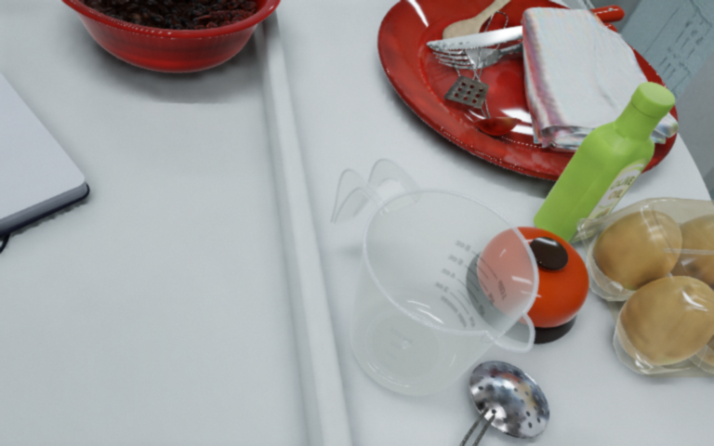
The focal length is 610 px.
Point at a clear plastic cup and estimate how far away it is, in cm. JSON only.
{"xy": [430, 317], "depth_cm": 35.3}
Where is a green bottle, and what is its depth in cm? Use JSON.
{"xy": [578, 195], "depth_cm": 37.9}
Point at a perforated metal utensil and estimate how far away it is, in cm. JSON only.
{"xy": [517, 403], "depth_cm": 31.6}
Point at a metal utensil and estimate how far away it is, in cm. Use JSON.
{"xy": [484, 37], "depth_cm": 53.9}
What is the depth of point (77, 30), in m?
0.456
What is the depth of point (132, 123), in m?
0.406
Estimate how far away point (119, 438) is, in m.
0.276
